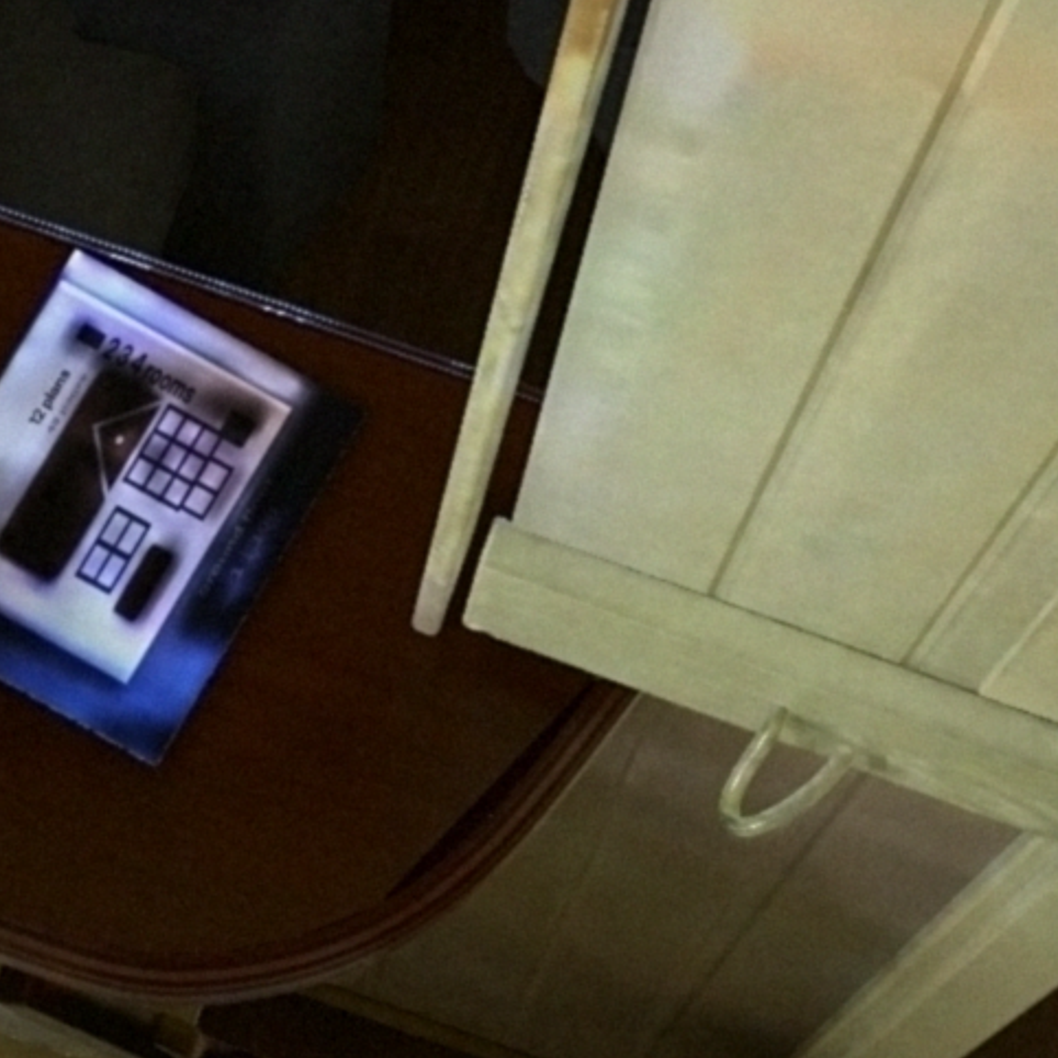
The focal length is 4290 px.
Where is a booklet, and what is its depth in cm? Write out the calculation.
Location: (44, 505)
Edges: (8, 684), (220, 329)
Size in the image = √((220 − 8)² + (684 − 329)²) = 413 px
True size ≈ 16.2 cm
Distance = focal length × true size / size in the image = 4290 × 16.2 / 413 = 168.3 cm
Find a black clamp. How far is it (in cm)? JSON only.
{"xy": [128, 1026], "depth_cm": 167.4}
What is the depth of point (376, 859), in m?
1.623
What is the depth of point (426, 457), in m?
1.659
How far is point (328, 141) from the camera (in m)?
2.589
